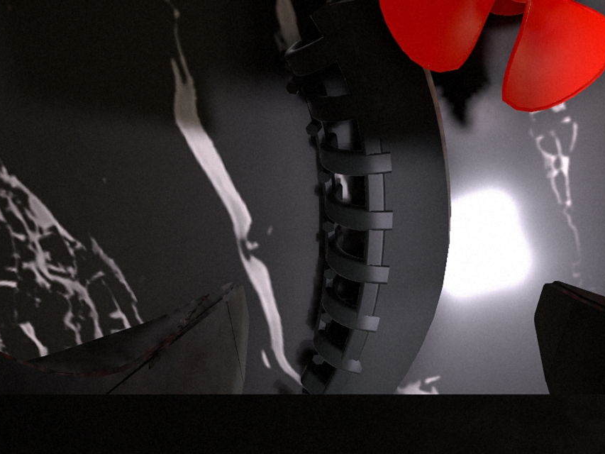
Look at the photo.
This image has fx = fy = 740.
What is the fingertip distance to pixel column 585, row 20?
It measures 0.066 meters.
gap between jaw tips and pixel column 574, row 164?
Something like 0.072 meters.
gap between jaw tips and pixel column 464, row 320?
About 0.072 meters straight-line.
